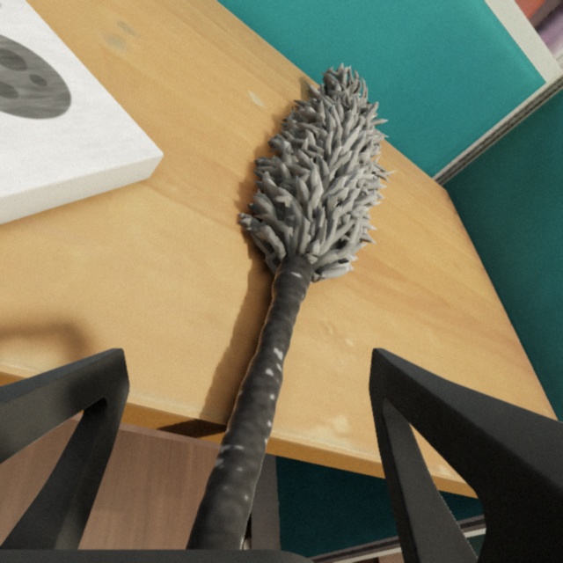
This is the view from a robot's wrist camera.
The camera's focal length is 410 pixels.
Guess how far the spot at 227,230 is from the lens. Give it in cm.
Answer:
31.2 centimeters
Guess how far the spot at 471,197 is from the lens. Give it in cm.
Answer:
79.5 centimeters
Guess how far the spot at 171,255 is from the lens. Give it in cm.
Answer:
26.1 centimeters
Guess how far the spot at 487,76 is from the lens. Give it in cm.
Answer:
71.4 centimeters
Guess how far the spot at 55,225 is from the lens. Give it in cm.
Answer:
21.9 centimeters
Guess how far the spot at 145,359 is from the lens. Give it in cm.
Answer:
21.0 centimeters
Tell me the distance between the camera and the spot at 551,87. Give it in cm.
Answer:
74.0 centimeters
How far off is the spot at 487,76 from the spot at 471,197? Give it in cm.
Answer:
20.9 centimeters
